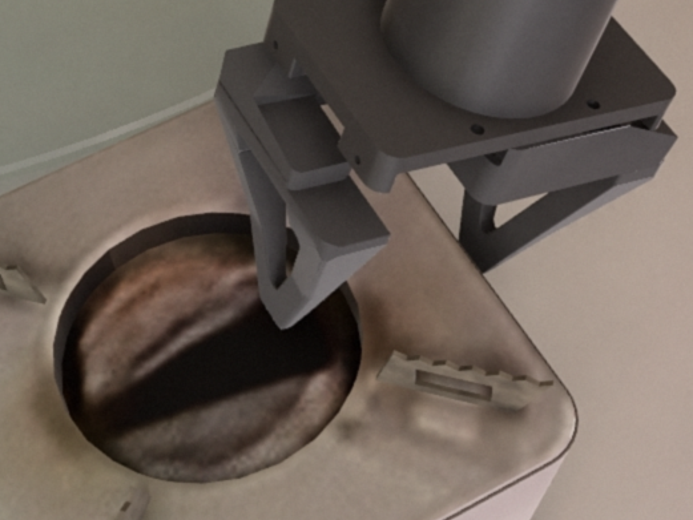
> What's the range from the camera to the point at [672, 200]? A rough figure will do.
23 in.
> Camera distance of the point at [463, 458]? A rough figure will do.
18 in.
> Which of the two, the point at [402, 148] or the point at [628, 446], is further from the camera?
The point at [628, 446].
